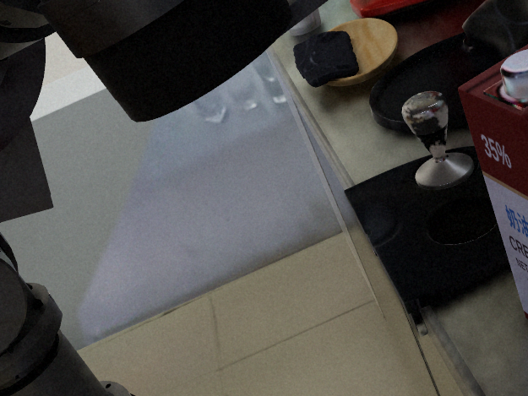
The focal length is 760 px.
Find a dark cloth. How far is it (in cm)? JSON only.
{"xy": [319, 56], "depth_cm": 105.6}
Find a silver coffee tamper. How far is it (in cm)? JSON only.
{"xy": [459, 167], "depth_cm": 72.4}
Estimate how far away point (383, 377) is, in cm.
170.7
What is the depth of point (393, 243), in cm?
67.4
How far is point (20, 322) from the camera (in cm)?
62.4
